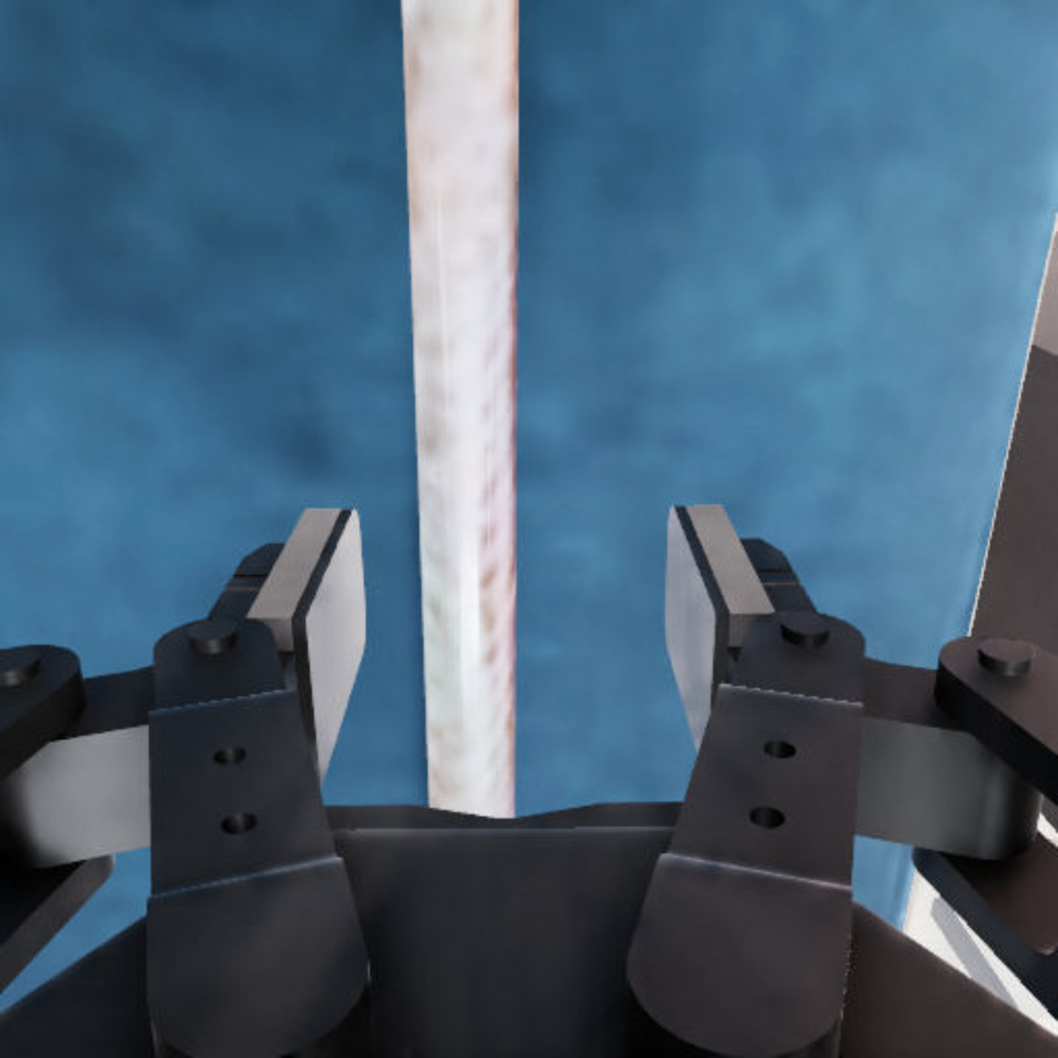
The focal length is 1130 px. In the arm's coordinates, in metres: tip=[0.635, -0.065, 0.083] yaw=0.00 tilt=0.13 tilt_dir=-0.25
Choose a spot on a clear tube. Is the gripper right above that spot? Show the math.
Clear tube: pixel (441, 135)
Where the gripper would land: (500, 535)
Offset right in the picture ≈ -0.007 m
Offset up in the picture ≈ 0.058 m
Picture right, in the arm's axes = (cos(yaw), sin(yaw)) = (cos(0.00), sin(0.00)) = (1.000, 0.000)
Picture up, in the arm's axes = (-sin(yaw), cos(yaw)) = (0.000, 1.000)
Move = offset right × picture right + offset up × picture up = -0.007 × (1.000, 0.000) + 0.058 × (0.000, 1.000) = (-0.007, 0.058) m
Target = tip + move = (0.635, -0.065) + (-0.007, 0.058) = (0.628, -0.007) m
Length of the move = √((-0.007)² + 0.058²) = 0.058 m
Lined up (within 0.02 m)? 0.058 ≥ 0.02, so no
